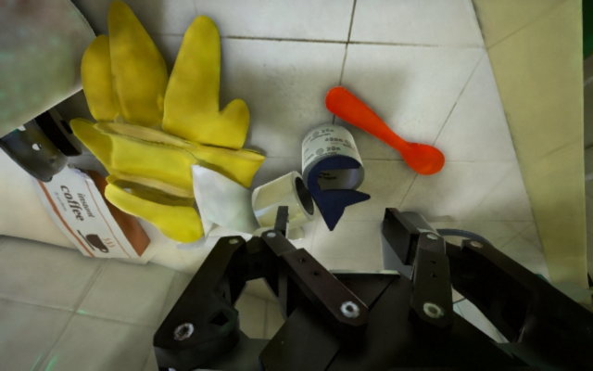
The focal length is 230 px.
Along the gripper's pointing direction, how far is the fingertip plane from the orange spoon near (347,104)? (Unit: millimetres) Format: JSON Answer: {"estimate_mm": 54}
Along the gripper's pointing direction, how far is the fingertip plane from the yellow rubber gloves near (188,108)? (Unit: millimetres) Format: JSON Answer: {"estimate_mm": 19}
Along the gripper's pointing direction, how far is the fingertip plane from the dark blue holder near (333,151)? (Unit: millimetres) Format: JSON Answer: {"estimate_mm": 25}
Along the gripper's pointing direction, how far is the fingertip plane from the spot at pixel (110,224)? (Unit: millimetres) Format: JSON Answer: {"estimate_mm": 95}
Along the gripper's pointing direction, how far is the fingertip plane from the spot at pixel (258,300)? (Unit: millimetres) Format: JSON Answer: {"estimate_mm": 245}
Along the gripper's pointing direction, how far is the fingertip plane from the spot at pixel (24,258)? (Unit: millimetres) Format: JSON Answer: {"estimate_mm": 89}
